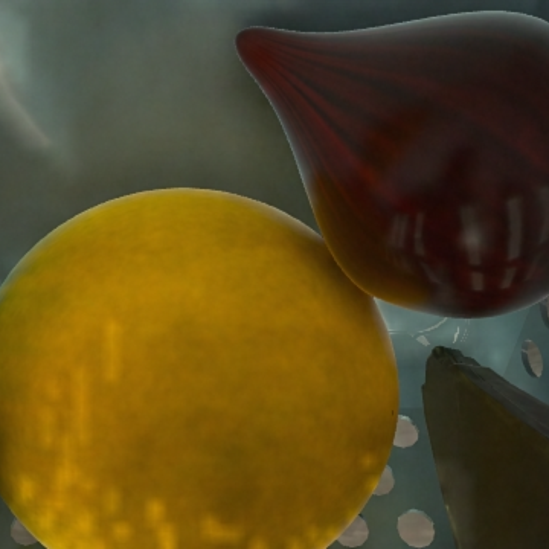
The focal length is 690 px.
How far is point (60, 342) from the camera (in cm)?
10.0
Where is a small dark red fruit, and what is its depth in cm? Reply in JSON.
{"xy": [507, 124], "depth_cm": 8.7}
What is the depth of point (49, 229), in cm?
15.4
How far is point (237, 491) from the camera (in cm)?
9.5
